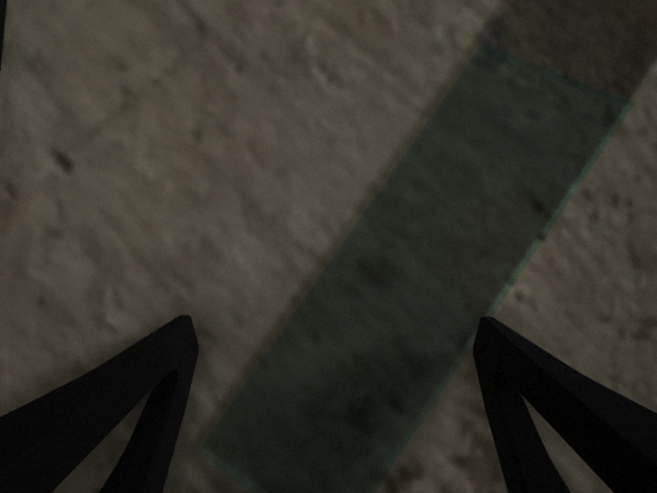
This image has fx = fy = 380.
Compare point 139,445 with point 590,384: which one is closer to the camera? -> point 590,384
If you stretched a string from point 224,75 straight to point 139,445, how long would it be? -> approximately 106 mm
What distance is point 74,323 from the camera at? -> approximately 115 mm
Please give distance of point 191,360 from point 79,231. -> approximately 53 mm
